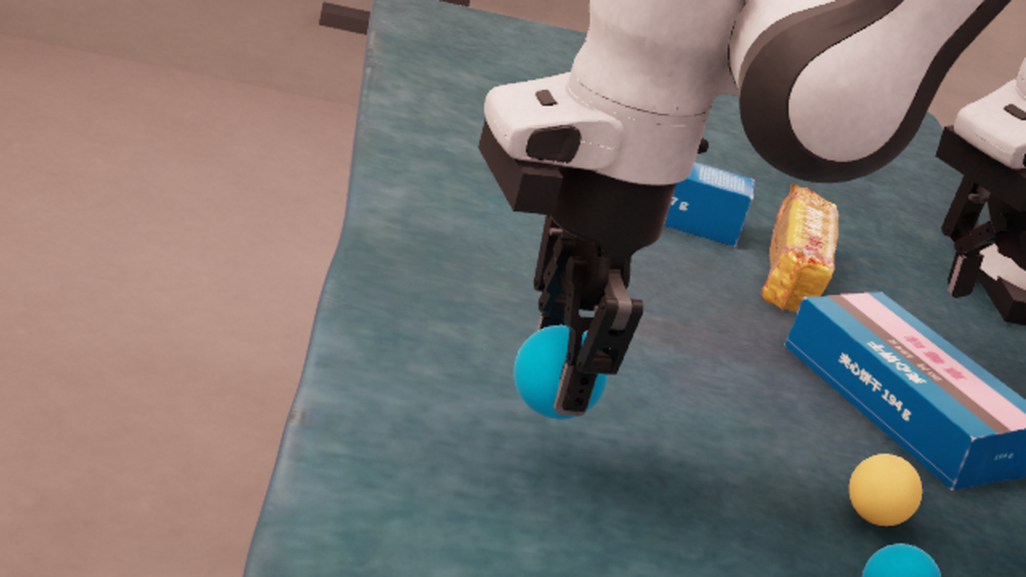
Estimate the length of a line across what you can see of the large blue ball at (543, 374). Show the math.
Real size ≈ 5.7 cm
Endpoints: (539, 330), (547, 416)
Apparent size = √((547 - 539)² + (416 - 330)²) = 86 px
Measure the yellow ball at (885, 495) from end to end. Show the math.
Real size ≈ 4.9 cm
Endpoints: (885, 453), (885, 525)
Apparent size = 525 - 453 = 72 px
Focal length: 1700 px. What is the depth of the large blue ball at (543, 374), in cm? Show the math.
Distance = focal length · real size / apparent size = 1700 · 5.7 / 86 = 112.7 cm
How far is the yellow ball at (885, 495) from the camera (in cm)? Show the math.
Distance = focal length · real size / apparent size = 1700 · 4.9 / 72 = 115.7 cm
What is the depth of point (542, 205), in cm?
100.9
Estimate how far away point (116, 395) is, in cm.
242.5
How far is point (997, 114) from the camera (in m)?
1.240
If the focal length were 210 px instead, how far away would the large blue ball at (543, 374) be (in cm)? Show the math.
Distance = focal length · real size / apparent size = 210 · 5.7 / 86 = 13.9 cm
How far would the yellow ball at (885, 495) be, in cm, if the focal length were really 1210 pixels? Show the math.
Distance = focal length · real size / apparent size = 1210 · 4.9 / 72 = 82.3 cm
